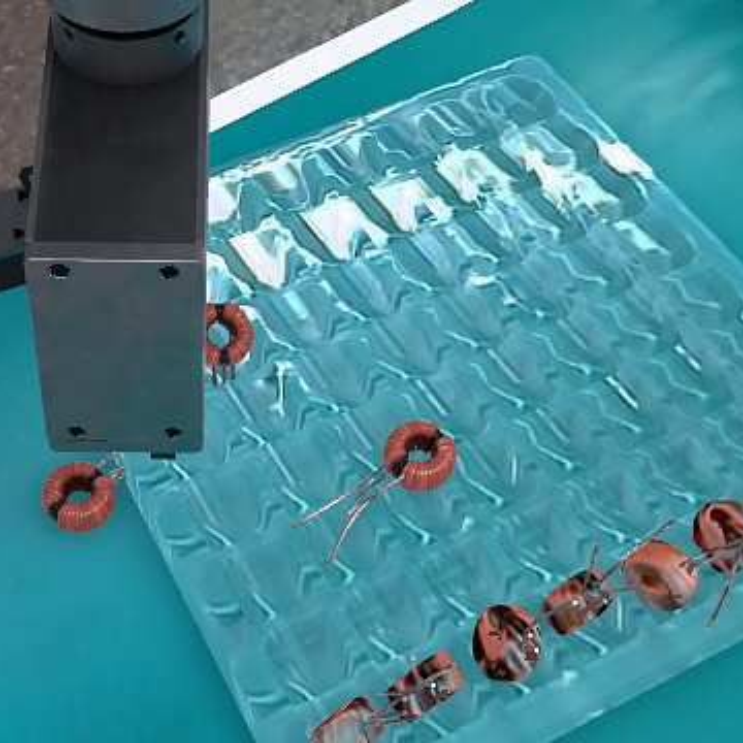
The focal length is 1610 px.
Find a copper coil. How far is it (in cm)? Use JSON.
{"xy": [67, 517], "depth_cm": 59.9}
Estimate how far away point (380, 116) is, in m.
0.732
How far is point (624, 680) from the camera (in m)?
0.564
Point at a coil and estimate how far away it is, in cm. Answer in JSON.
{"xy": [585, 585], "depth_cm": 55.7}
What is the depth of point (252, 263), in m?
0.688
